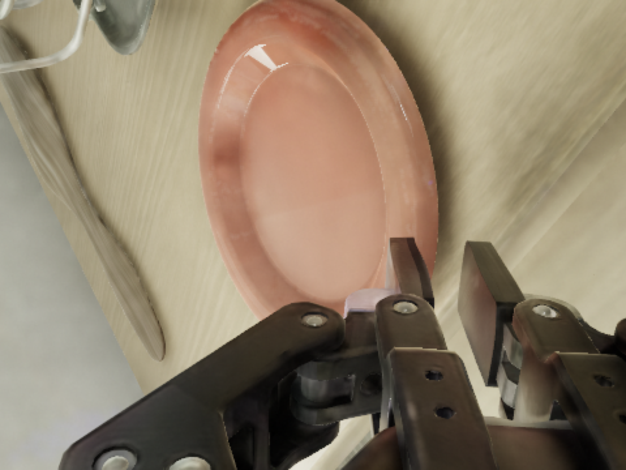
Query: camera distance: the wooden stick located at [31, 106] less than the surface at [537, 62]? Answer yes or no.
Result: no
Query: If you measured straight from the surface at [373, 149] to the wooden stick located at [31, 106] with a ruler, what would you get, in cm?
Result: 37.6 cm
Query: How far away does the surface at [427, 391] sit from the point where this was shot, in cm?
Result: 9.2 cm
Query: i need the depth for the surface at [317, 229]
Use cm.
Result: 23.6 cm
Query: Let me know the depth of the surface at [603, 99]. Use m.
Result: 0.143 m
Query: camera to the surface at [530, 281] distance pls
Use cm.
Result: 41.5 cm
